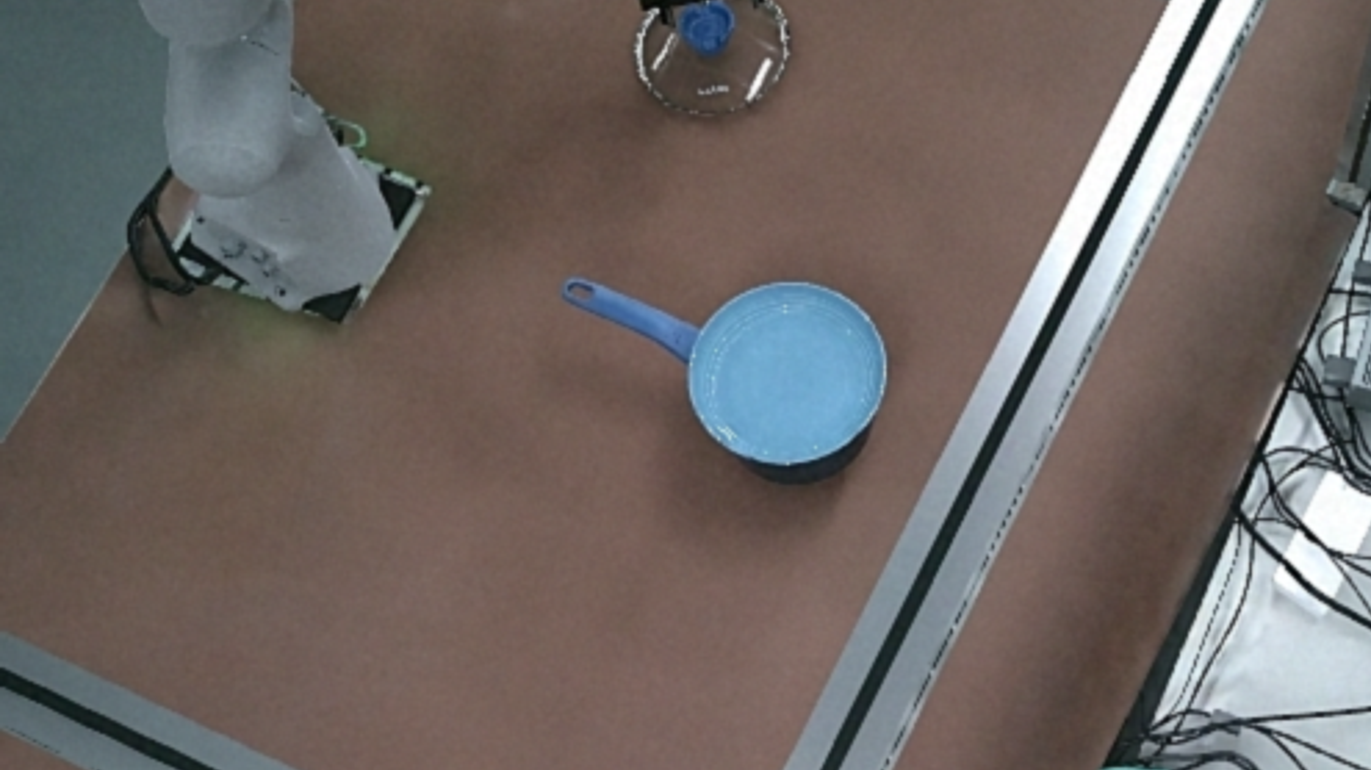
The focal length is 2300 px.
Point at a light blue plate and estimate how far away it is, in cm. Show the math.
Position in the image: (790, 375)
Endpoints: (720, 440), (855, 304)
Size in pixels = √((855 − 720)² + (440 − 304)²) = 192 px
Actual size ≈ 19.5 cm
Depth = focal length × actual size ÷ size in pixels = 2300 × 19.5 ÷ 192 = 233.6 cm
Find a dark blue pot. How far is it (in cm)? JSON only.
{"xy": [674, 333], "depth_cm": 233.7}
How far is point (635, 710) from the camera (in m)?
2.306
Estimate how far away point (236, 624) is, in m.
2.361
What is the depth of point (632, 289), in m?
2.464
